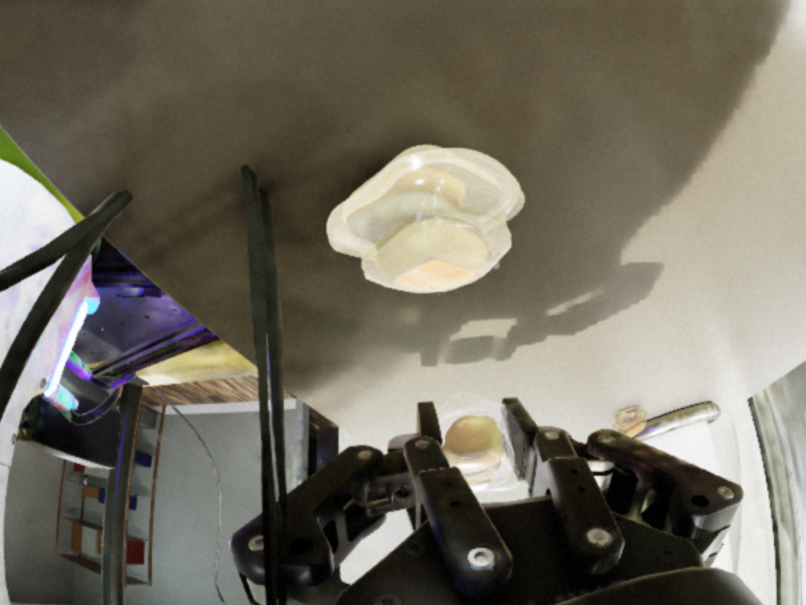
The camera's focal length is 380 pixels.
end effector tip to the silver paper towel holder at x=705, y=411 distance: 17 in
